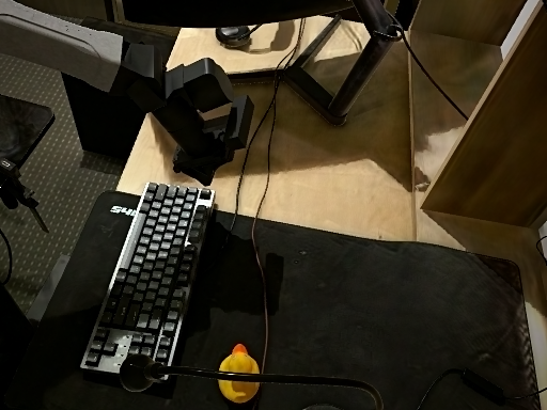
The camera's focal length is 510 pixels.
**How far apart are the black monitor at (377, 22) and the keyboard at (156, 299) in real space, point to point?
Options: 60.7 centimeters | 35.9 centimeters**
60.7 centimeters

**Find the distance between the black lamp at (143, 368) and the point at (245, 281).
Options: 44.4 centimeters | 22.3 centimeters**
44.4 centimeters

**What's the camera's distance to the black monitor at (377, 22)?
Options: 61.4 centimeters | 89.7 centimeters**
89.7 centimeters

